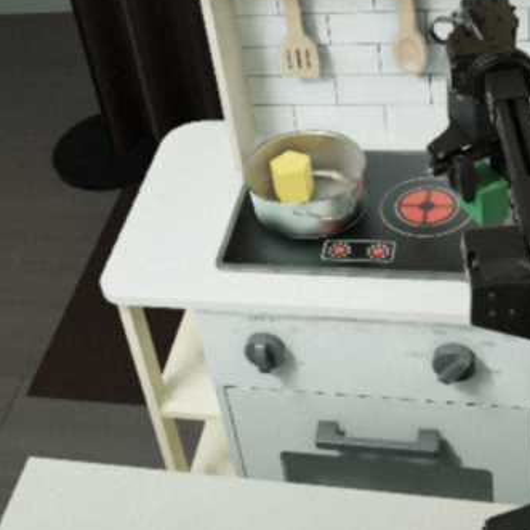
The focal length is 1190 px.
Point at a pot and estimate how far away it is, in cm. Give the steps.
Pixel: (324, 207)
Endpoints: (243, 183), (363, 183)
Apparent size = 363 − 243 = 120 px
Real size ≈ 11.5 cm
Depth = focal length × real size ÷ apparent size = 1190 × 11.5 ÷ 120 = 114.0 cm
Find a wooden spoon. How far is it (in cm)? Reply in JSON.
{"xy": [407, 56], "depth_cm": 118.8}
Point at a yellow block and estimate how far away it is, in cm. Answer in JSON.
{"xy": [290, 170], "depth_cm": 117.8}
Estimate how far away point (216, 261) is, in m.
1.16
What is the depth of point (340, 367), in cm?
113.9
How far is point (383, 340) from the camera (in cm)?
110.0
